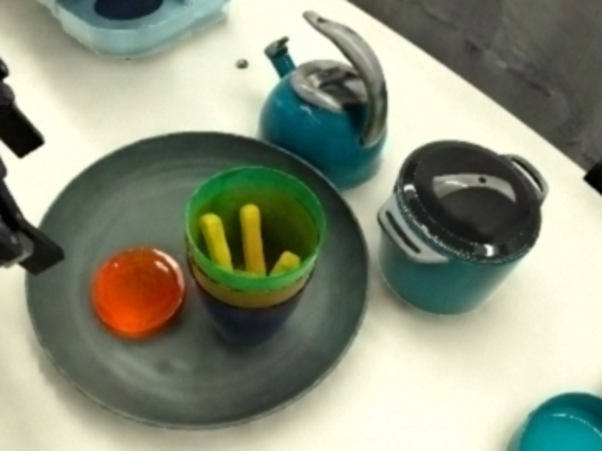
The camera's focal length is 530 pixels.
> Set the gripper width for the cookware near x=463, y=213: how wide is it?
4.3 in
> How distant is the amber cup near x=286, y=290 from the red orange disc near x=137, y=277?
5.7 in
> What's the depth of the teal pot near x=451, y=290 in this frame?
14.2 in
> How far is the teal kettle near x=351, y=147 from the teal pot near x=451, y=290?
5.9 in
